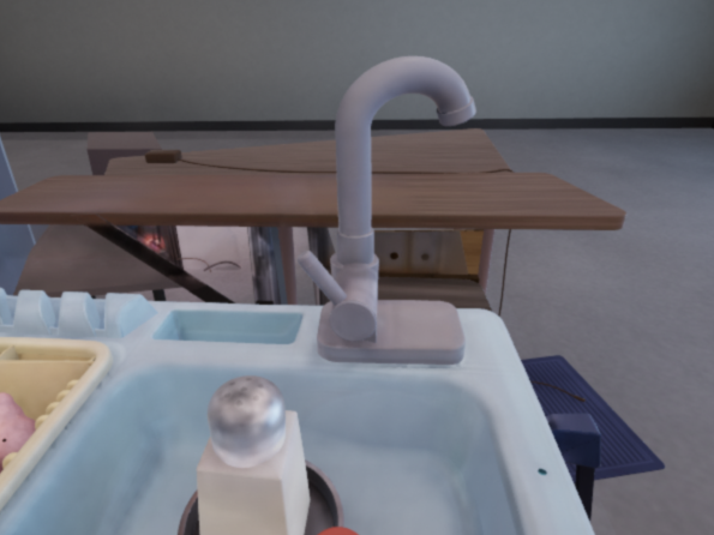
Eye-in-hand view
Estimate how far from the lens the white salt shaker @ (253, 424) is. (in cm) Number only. 14.6
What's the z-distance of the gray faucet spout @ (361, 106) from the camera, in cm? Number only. 23.1
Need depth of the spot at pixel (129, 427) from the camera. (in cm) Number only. 26.3
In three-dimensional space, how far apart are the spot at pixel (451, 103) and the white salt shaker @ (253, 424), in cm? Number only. 20.0
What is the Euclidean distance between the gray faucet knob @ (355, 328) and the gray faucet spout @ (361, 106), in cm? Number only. 11.3
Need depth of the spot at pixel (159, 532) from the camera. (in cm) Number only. 23.8
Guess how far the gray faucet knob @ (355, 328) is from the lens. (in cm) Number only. 23.9
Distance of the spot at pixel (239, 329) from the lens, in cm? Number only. 32.7
